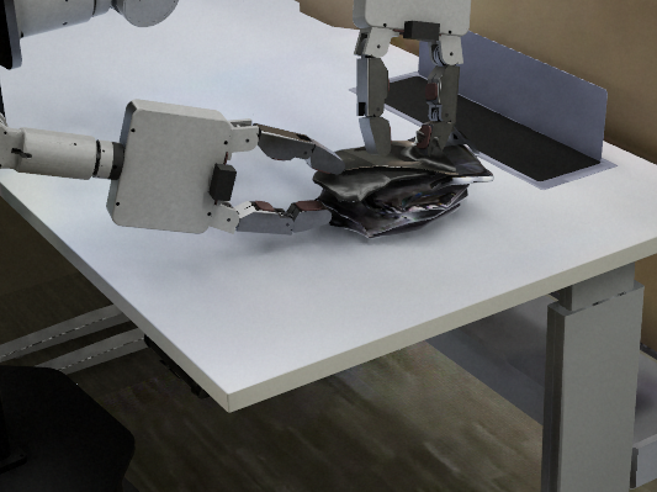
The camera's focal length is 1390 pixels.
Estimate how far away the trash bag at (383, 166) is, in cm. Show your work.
True size ≈ 17.0 cm
Edges: (319, 185), (441, 149)
Apparent size = √((441 − 319)² + (185 − 149)²) = 127 px
Distance from the camera = focal length × true size ÷ apparent size = 1390 × 17.0 ÷ 127 = 186.1 cm
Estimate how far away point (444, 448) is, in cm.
272.5
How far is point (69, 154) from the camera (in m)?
1.656
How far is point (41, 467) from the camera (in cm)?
226.8
